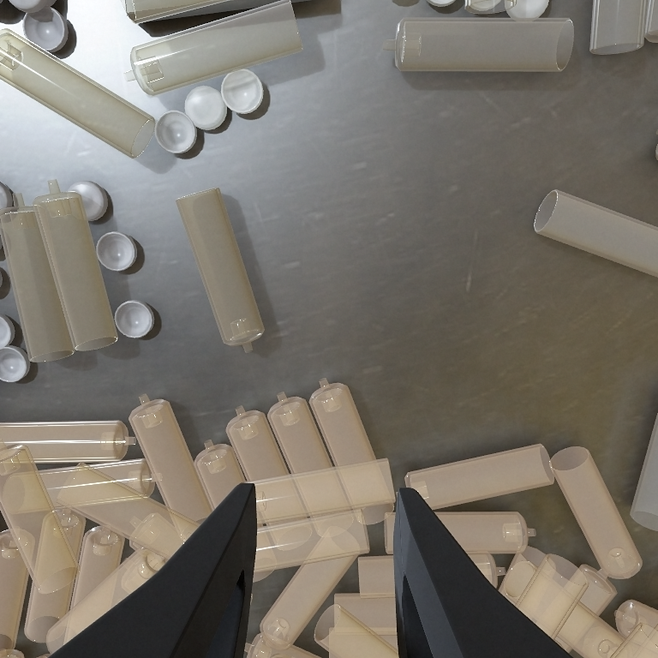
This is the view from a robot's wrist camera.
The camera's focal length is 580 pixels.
Q1. What's the span of the translucent vial at (x=247, y=323) along its longest direction, in cm? Roughly is fine. Write numbers in words.
A1. Five centimetres

Q2. How far from the camera would you say the translucent vial at (x=247, y=323) is, in cm? Roughly is fine. Write numbers in words.
A2. Nineteen centimetres

Q3. Determine whether the translucent vial at (x=247, y=323) is narrower than 3 centimetres.
A3. Yes

